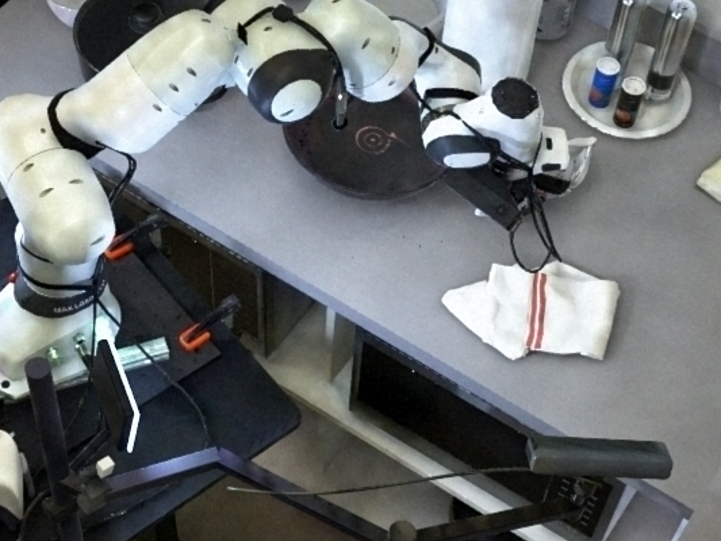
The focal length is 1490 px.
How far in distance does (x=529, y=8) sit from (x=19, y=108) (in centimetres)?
89.5

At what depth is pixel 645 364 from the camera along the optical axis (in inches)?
91.18

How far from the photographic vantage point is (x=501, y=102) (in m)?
2.138

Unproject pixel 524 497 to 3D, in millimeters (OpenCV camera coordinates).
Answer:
(282, 391, 2552)

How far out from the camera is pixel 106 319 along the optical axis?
2.117 m

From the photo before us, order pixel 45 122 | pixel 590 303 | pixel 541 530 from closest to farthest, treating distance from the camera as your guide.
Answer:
pixel 45 122 → pixel 590 303 → pixel 541 530

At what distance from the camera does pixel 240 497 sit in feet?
10.357

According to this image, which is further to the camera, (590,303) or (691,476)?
(590,303)

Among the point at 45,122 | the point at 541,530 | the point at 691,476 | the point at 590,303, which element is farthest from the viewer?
the point at 541,530

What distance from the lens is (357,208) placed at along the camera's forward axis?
2461mm

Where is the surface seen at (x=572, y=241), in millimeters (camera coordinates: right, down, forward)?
(350, -48, 2446)

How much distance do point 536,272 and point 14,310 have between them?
767 millimetres

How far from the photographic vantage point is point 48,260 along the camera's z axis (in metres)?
1.963

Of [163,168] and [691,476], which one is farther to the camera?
[163,168]

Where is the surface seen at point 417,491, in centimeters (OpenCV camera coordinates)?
(11.6, 45.2, 303.5)

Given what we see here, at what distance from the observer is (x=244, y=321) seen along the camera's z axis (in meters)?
2.692

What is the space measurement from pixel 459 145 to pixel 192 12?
0.488 metres

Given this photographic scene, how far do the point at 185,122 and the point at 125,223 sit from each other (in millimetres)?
266

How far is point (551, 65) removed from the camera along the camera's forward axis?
2669 millimetres

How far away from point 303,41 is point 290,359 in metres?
0.998

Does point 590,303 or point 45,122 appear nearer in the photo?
point 45,122

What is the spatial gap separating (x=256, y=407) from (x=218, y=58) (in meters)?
0.578

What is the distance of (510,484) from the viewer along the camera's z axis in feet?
8.364
